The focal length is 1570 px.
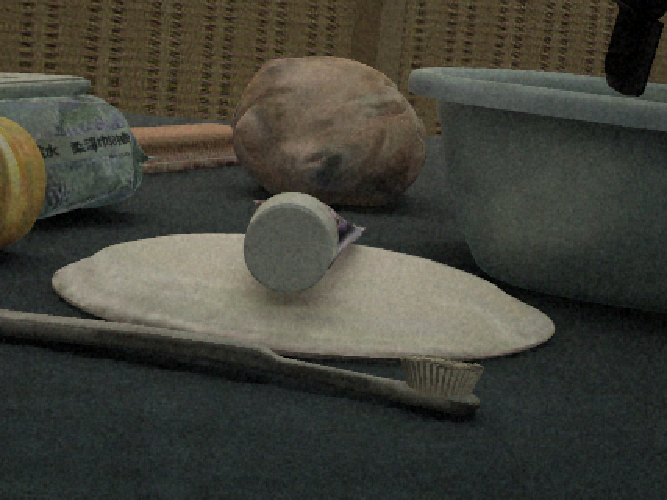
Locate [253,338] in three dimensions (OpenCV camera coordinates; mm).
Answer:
(-29, 32, 563)

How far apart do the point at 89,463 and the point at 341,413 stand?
101mm

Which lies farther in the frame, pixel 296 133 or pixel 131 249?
pixel 296 133

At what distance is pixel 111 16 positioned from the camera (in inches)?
71.39

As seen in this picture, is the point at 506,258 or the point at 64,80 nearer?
the point at 506,258

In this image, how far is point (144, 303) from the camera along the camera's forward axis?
588 mm

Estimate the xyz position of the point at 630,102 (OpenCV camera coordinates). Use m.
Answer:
(0.125, -0.062, 0.662)

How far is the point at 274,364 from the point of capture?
0.520 metres

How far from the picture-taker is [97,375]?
50.8 cm

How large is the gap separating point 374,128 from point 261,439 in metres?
0.519

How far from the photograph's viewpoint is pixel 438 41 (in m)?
1.983

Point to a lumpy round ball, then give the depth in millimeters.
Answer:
(336,133), 951 millimeters

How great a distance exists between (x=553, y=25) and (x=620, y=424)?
156.1 centimetres

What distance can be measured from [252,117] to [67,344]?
442 mm

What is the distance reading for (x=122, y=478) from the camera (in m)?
0.407

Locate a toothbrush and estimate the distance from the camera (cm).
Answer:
[442,392], 49.8 cm

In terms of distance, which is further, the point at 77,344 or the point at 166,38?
the point at 166,38

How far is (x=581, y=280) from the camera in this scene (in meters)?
0.716

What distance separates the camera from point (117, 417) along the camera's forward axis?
462 millimetres
